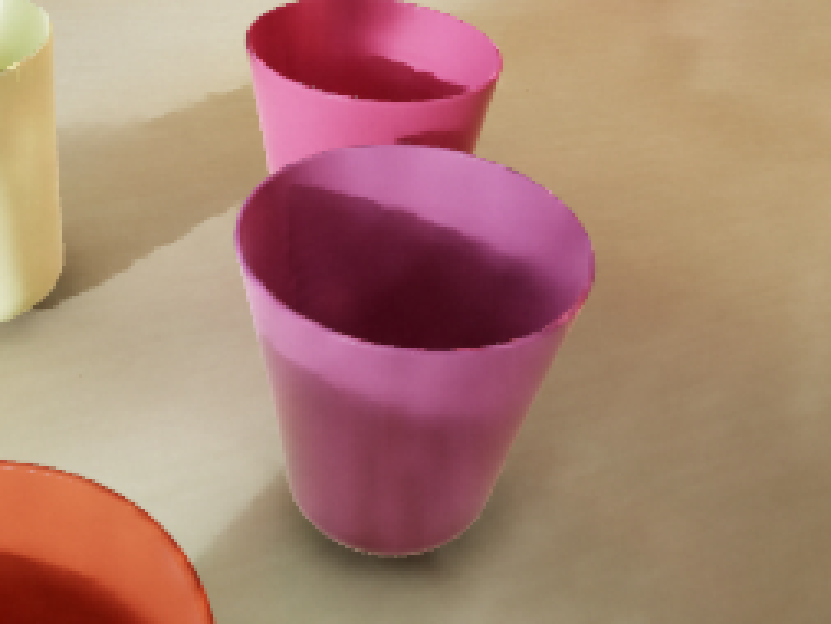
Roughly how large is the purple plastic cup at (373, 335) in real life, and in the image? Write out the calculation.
True size: about 9.6 cm
Opposite edges: (294, 498), (463, 151)
Size in the image = sqrt((463 - 294)^2 + (498 - 151)^2) = 386 px
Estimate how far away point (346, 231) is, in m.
0.213
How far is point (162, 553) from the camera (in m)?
0.116
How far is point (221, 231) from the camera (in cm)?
31.5
